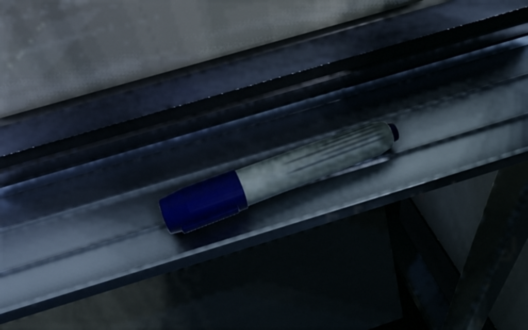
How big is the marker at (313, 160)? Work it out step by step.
Real size ≈ 12.2 cm
Endpoints: (163, 218), (397, 129)
Size in pixels = √((397 - 163)² + (218 - 129)²) = 250 px
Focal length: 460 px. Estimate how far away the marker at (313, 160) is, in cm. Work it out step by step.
Distance from the camera = focal length × real size / size in pixels = 460 × 12.2 / 250 = 22.4 cm
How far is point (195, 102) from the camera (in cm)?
25.5
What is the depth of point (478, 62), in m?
0.28
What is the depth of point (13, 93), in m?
0.23
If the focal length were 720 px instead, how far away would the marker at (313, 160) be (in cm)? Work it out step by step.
Distance from the camera = focal length × real size / size in pixels = 720 × 12.2 / 250 = 35.1 cm
